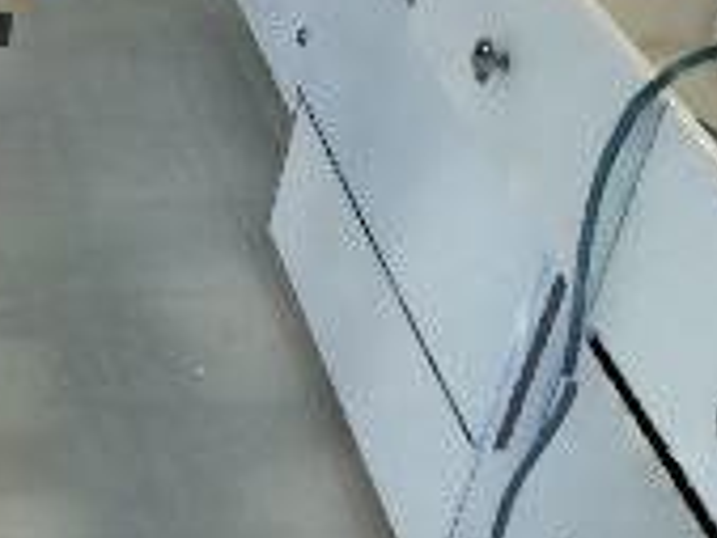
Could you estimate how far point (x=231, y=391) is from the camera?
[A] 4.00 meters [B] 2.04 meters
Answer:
B
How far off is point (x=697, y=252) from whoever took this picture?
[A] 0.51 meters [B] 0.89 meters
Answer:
B
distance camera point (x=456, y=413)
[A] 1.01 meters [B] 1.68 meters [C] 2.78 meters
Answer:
B
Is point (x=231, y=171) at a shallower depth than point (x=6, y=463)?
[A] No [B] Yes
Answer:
A
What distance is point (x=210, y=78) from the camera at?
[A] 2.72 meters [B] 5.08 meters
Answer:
A
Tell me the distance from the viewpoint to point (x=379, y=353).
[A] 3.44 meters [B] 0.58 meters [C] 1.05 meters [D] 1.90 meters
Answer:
D
